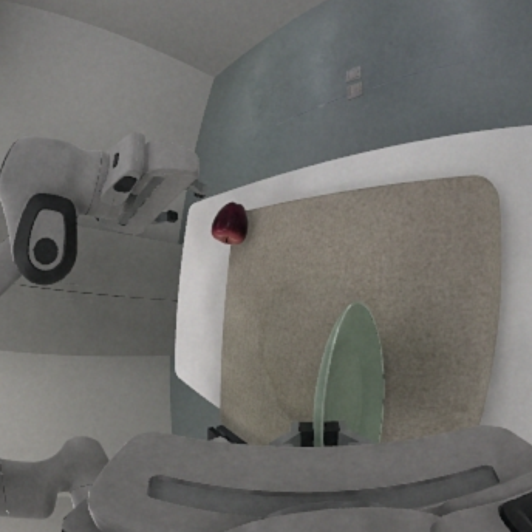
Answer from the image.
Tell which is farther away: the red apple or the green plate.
the red apple

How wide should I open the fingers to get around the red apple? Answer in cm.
6.0cm

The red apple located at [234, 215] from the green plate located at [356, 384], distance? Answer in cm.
34.9cm

